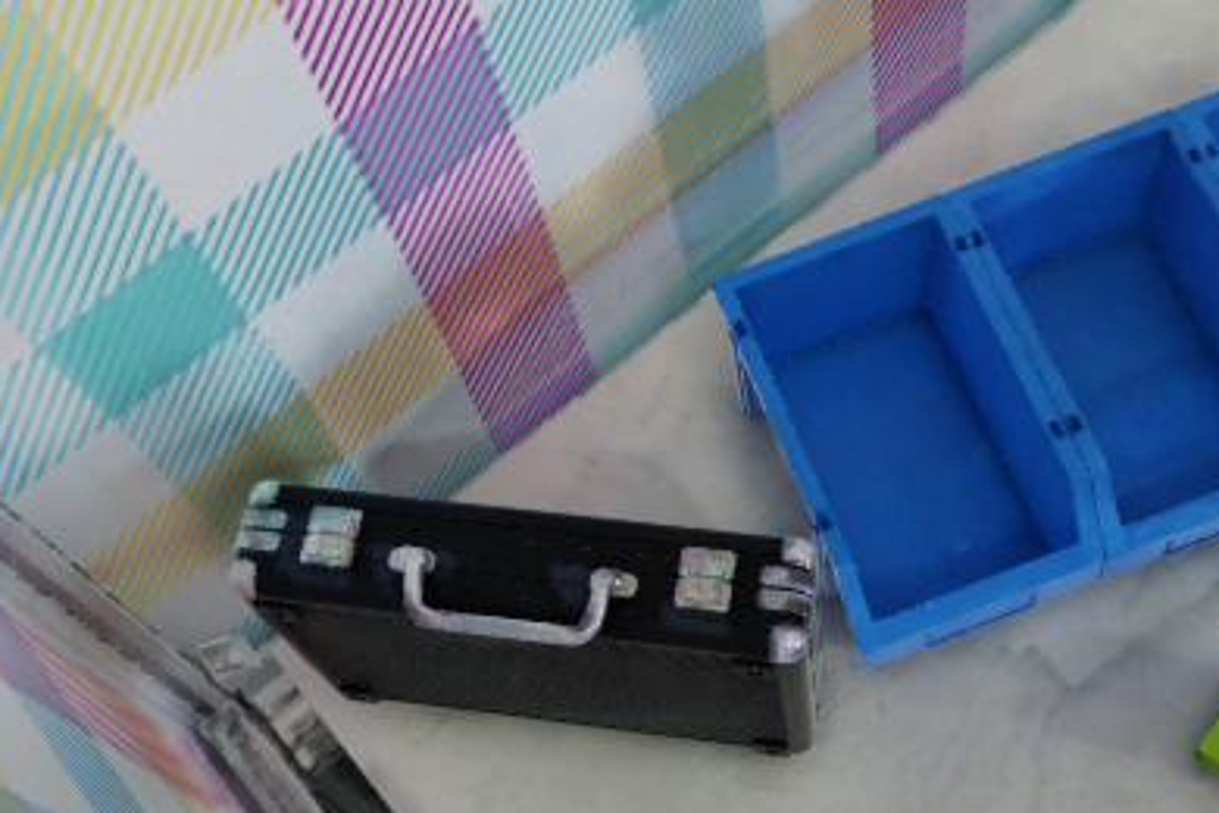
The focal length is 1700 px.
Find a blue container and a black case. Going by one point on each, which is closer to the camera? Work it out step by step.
Blue container: at (1114, 348), depth ≈ 110.3 cm
Black case: at (554, 648), depth ≈ 88.2 cm
Depths: 88.2 < 110.3
Answer: black case
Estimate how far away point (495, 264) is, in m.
1.01
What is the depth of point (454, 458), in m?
1.14
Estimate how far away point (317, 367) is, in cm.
96.3
